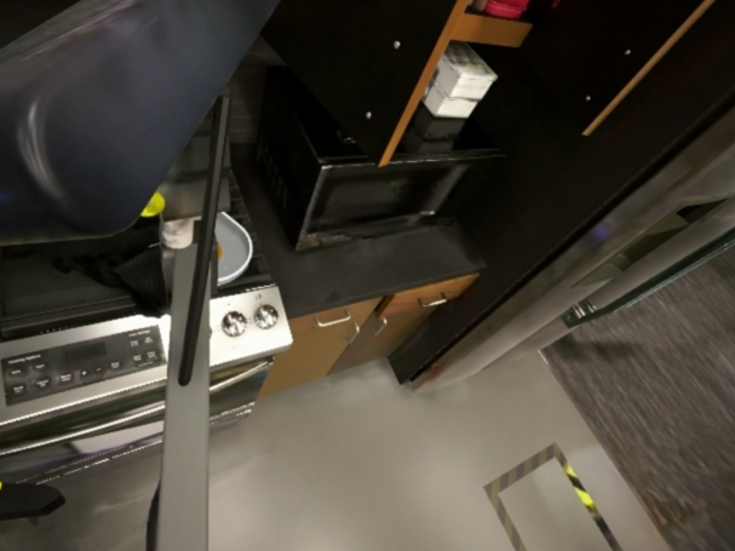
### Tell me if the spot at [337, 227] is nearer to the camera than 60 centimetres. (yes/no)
no

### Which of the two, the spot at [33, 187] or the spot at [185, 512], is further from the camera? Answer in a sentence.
In this photo, of the spot at [33, 187] and the spot at [185, 512], the more distant one is the spot at [185, 512].

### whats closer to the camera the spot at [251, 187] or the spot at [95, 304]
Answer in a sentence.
Between the spot at [251, 187] and the spot at [95, 304], the one more in the foreground is the spot at [95, 304].

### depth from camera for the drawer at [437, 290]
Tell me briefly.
The drawer at [437, 290] is at a depth of 127.6 centimetres.

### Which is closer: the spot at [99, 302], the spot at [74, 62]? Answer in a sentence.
Measured from the camera, the closer of the spot at [99, 302] and the spot at [74, 62] is the spot at [74, 62].

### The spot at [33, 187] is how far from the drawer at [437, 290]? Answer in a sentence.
The actual distance between the drawer at [437, 290] and the spot at [33, 187] is close to 124.8 centimetres.

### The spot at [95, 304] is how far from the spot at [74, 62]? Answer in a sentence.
Measured point to point, the spot at [74, 62] and the spot at [95, 304] are 79.4 centimetres apart.

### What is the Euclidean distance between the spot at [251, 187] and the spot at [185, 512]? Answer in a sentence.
The actual distance between the spot at [251, 187] and the spot at [185, 512] is close to 110.0 centimetres.

